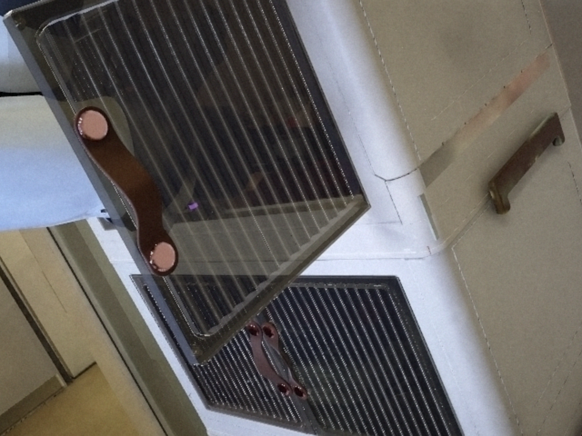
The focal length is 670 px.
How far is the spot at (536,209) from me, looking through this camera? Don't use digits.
five hundred eighty-four millimetres
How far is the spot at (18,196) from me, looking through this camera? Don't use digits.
four hundred twelve millimetres
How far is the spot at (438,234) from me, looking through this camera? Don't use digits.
four hundred seventy-eight millimetres
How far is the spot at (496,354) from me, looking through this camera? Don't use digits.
five hundred twenty-four millimetres
